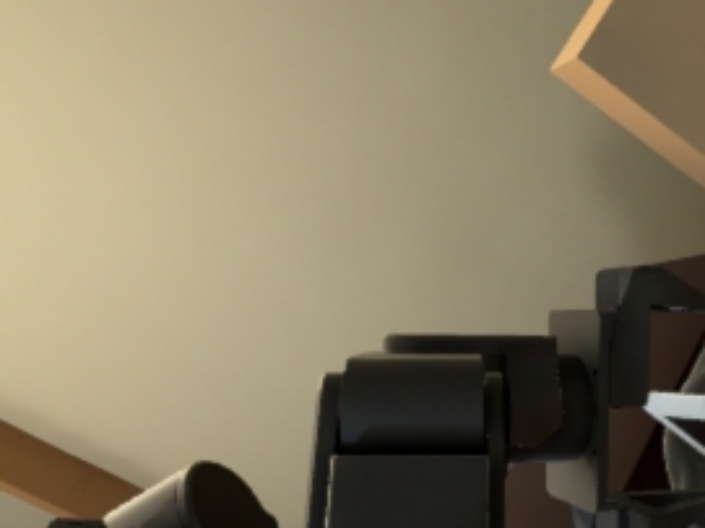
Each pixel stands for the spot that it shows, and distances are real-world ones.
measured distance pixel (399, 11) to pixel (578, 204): 0.62 metres
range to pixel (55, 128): 2.21 metres
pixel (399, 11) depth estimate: 2.25 metres
